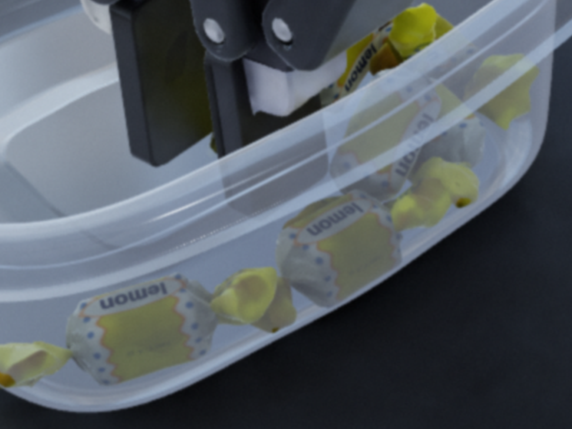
What is the distance between the camera and pixel (151, 119)? Measure in cm. Number only.
38.9
distance from camera to pixel (409, 25)? Measure in cm. Number only.
37.4
Estimate the distance from the camera to pixel (430, 23). Measure in cm. Number only.
37.6
